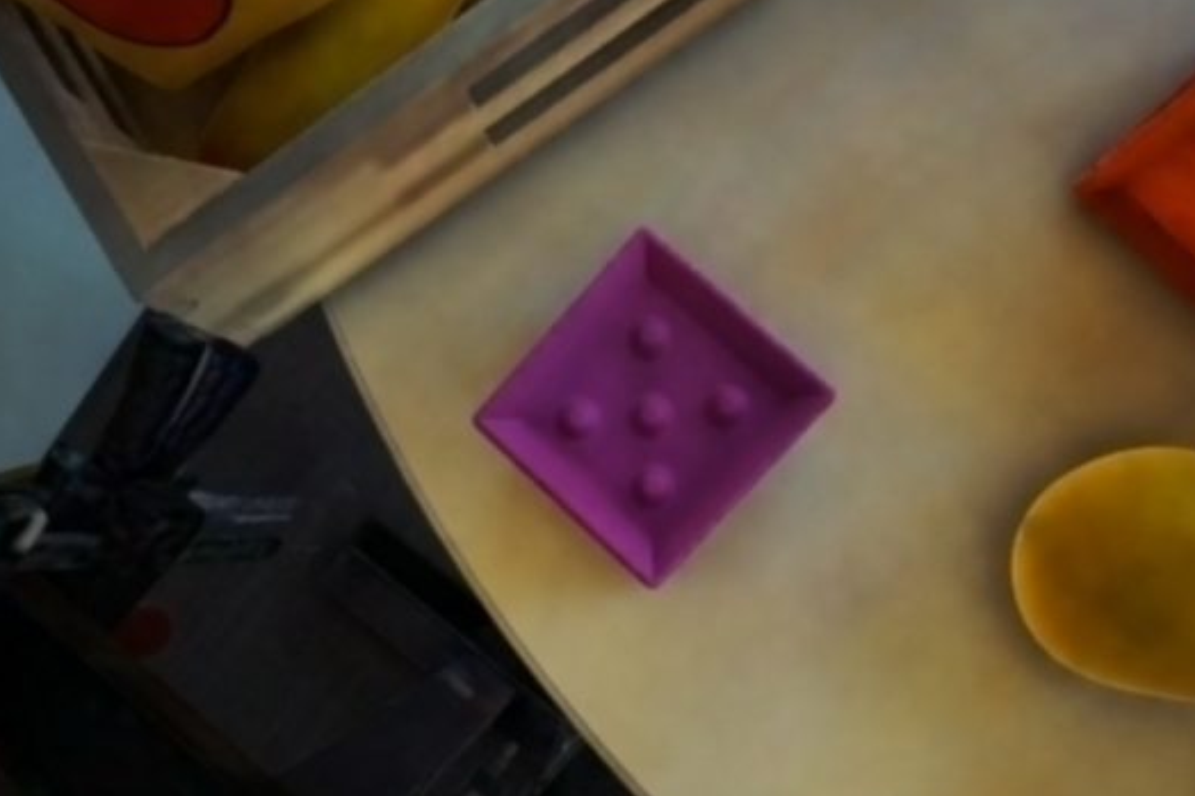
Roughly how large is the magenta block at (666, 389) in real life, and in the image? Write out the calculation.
Real size ~ 5.5 cm
Opposite edges: (560, 505), (742, 308)
Size in pixels = sqrt((742 - 560)**2 + (505 - 308)**2) = 268 px
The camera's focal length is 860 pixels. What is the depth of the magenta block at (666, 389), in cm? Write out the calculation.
Depth = focal length * real size / size in pixels = 860 * 5.5 / 268 = 17.6 cm
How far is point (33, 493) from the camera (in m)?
0.326
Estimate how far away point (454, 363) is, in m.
0.239
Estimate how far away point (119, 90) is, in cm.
24.9
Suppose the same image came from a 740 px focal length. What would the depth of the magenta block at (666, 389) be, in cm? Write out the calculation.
Depth = focal length * real size / size in pixels = 740 * 5.5 / 268 = 15.2 cm
